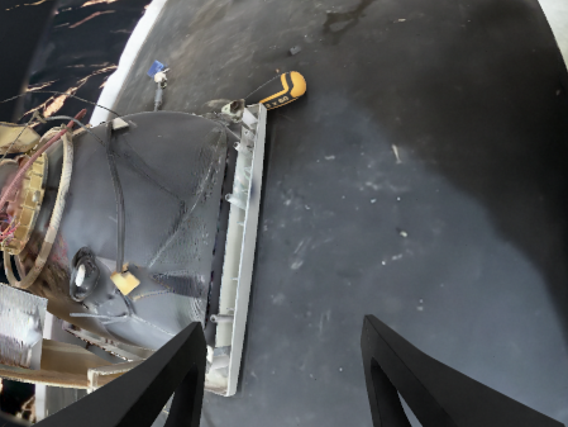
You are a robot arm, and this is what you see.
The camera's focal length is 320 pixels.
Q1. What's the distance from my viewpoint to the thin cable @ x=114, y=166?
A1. 0.200 m

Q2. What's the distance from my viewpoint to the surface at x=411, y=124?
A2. 0.274 m

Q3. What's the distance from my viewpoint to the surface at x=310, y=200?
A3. 0.302 m

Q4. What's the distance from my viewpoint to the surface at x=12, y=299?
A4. 0.154 m

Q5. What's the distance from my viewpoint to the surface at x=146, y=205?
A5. 0.236 m

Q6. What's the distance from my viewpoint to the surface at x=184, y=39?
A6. 0.551 m

